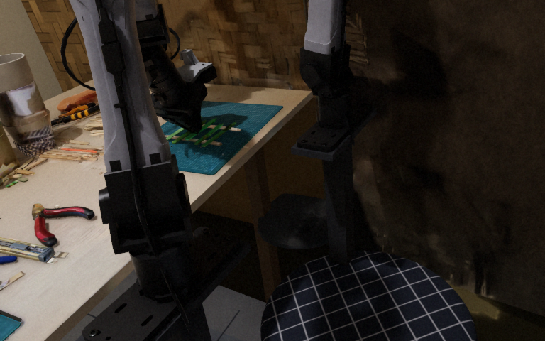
Query: how far is it the red handled pliers at (45, 234) to the surface at (178, 178)
Measure in mm. Number only.
Result: 278
Query: Depth of the surface at (125, 123) from the viewer (mm)? Number only.
Result: 441
Query: What's the depth of the green cutting mat at (205, 159) in this frame (mm)? Number only.
Result: 801
Query: What distance is the surface at (215, 255) from the camera at (mm)? Number only.
Result: 552
Query: Not the pixel distance, the real one: how far is the green cutting mat at (205, 159) from the surface at (215, 255) (mm)? Number only.
Result: 281
Query: Quick check: how far is the surface at (242, 133) from the surface at (125, 123) (mm)? Number only.
Result: 445
